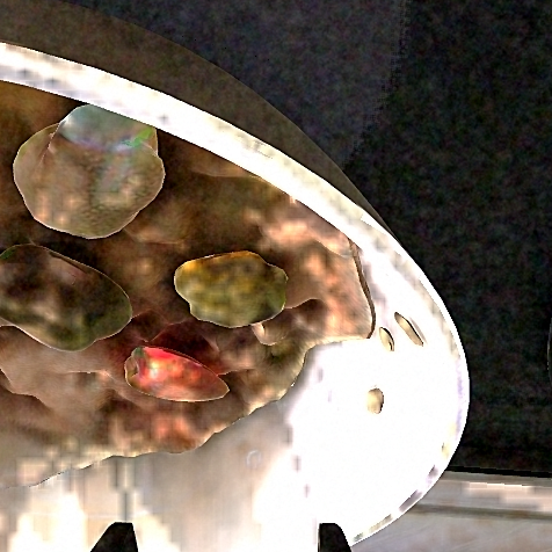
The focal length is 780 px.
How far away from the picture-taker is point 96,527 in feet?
0.623

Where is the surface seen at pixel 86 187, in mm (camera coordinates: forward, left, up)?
(124, 30, 14)

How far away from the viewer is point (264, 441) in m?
0.181

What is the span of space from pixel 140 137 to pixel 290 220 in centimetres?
3.0

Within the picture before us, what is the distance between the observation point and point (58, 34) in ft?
0.278

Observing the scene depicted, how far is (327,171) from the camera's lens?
0.095m

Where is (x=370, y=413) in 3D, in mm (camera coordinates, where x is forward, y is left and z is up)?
(153, -19, -28)

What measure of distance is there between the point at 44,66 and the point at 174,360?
96mm

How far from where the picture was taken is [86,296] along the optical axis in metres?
0.141

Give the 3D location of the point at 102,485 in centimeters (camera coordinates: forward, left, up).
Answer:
(19.3, 4.4, -5.3)

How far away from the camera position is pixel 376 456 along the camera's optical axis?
154mm

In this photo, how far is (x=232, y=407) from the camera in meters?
0.184

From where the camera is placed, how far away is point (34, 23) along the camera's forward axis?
8.6 cm

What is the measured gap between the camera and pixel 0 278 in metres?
0.140
